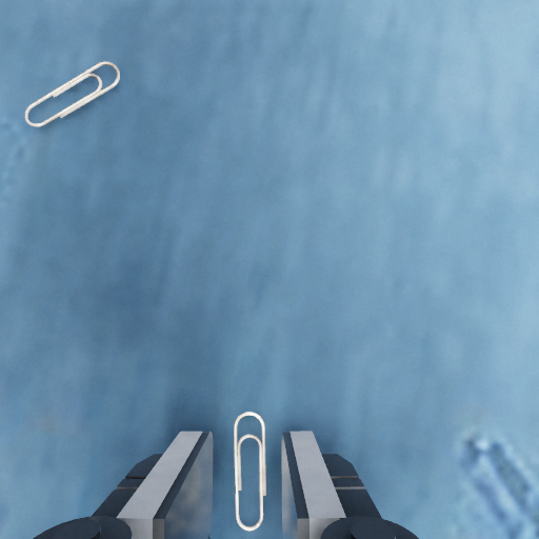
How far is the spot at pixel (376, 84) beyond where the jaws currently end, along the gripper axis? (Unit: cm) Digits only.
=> 1.5
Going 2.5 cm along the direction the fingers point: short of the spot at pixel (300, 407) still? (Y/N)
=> N
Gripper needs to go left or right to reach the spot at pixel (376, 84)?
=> right
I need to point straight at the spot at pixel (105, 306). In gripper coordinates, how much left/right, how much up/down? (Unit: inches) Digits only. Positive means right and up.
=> -1.5, 1.5
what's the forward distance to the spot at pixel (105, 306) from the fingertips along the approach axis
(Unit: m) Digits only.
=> 0.015
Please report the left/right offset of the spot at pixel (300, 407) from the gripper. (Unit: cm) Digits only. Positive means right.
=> 1.3
